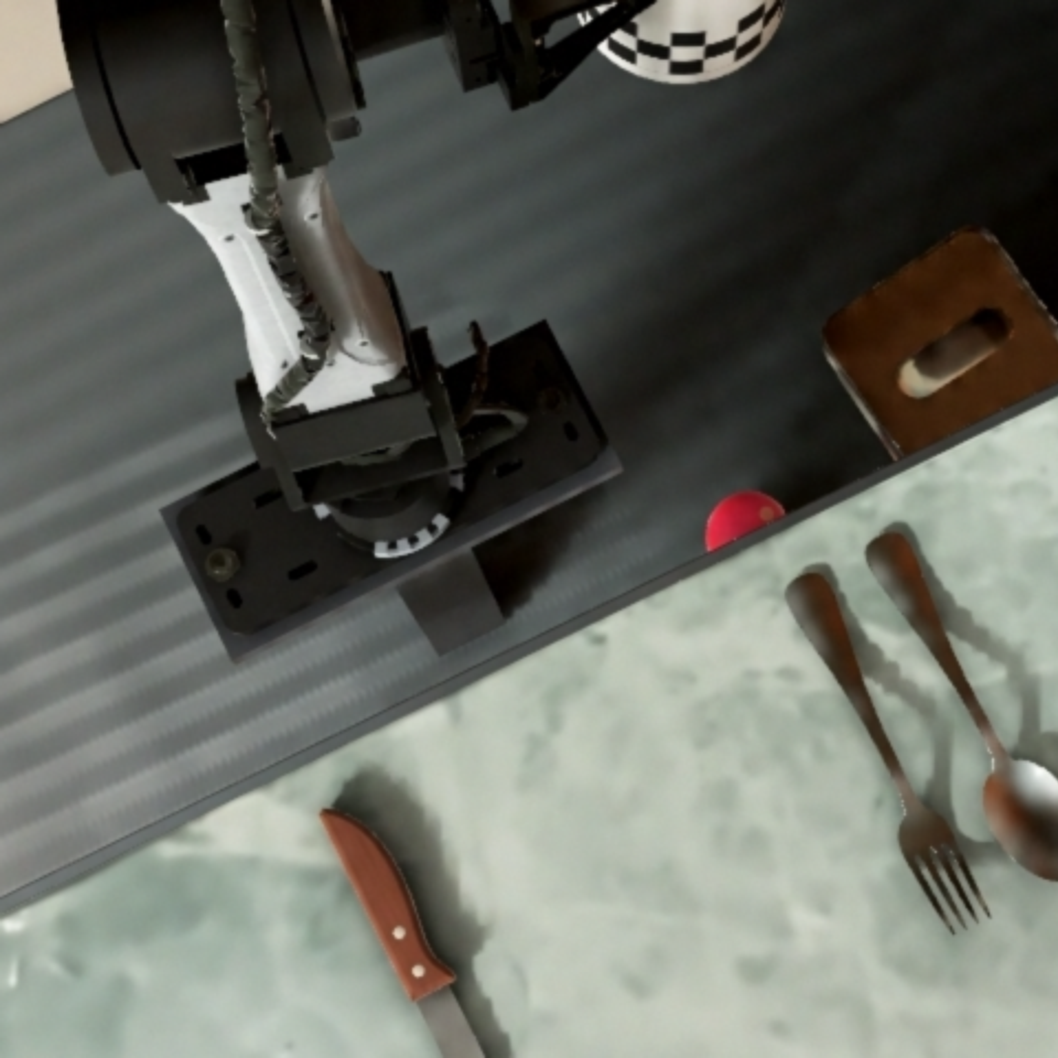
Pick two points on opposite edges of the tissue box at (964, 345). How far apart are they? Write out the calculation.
Real span ≈ 7.5 cm
Edges: (901, 387), (1008, 317)
Span in pixels = √((1008 − 901)² + (387 − 317)²) = 128 px
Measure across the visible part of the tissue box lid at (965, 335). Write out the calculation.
Real span ≈ 12.4 cm
Edges: (860, 407), (1033, 290)
Span in pixels = √((1033 − 860)² + (407 − 290)²) = 209 px
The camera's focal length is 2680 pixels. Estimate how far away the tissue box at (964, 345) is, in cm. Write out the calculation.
Depth = focal length × real span / span in pixels = 2680 × 7.5 / 128 = 157.0 cm
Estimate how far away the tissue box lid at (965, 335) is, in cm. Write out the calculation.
Depth = focal length × real span / span in pixels = 2680 × 12.4 / 209 = 159.0 cm
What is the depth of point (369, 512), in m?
1.229
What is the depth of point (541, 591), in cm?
161.4
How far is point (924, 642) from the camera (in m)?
1.281
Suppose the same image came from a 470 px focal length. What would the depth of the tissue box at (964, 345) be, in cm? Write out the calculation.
Depth = focal length × real span / span in pixels = 470 × 7.5 / 128 = 27.5 cm
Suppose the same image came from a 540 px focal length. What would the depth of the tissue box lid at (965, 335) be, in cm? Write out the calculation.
Depth = focal length × real span / span in pixels = 540 × 12.4 / 209 = 32.0 cm
